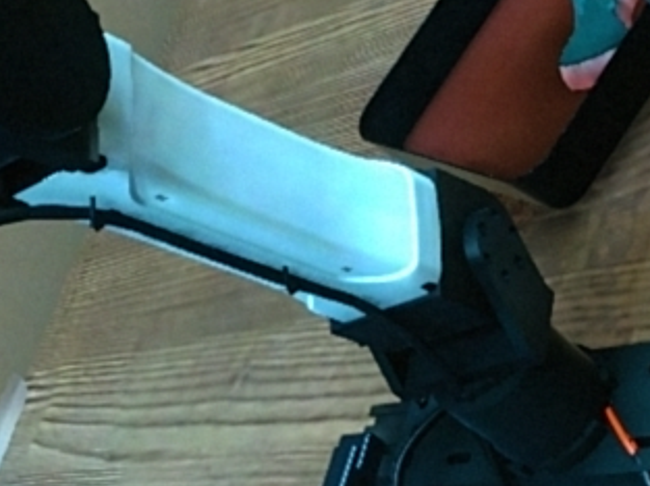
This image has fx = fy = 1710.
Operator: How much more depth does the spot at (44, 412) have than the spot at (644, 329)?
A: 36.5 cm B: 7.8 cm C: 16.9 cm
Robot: A: 36.5 cm
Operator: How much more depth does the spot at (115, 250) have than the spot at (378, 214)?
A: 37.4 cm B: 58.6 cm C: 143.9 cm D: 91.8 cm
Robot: B: 58.6 cm
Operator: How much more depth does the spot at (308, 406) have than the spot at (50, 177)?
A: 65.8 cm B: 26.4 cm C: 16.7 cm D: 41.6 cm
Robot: D: 41.6 cm
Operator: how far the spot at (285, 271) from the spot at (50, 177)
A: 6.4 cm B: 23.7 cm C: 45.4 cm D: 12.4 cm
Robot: D: 12.4 cm
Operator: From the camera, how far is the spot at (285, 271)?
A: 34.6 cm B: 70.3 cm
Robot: B: 70.3 cm
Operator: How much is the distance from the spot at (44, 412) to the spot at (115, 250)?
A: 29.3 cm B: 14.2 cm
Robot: B: 14.2 cm
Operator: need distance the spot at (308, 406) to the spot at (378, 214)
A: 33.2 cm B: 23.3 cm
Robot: A: 33.2 cm
